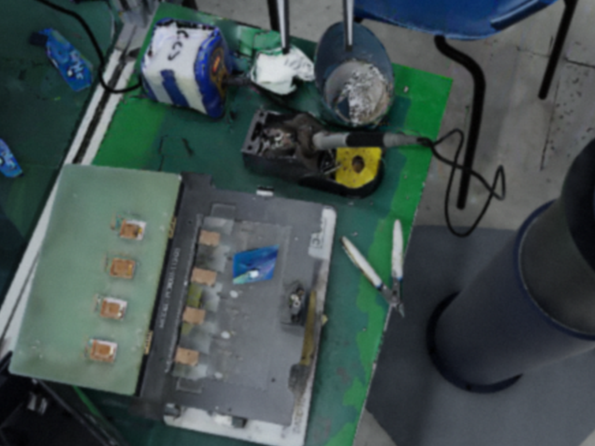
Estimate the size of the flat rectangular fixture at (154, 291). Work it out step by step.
Physical size ≈ 35.0 cm
Opposite edges: (35, 266), (320, 328)
Size in pixels = √((320 − 35)² + (328 − 266)²) = 292 px
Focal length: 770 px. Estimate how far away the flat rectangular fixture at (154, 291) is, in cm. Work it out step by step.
Distance from the camera = focal length × physical size / size in pixels = 770 × 35.0 / 292 = 92.3 cm
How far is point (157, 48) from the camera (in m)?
1.009
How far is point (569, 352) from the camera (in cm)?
101.6
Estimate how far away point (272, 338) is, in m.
0.849
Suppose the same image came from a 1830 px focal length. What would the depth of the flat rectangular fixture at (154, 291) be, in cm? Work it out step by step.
Distance from the camera = focal length × physical size / size in pixels = 1830 × 35.0 / 292 = 219.3 cm
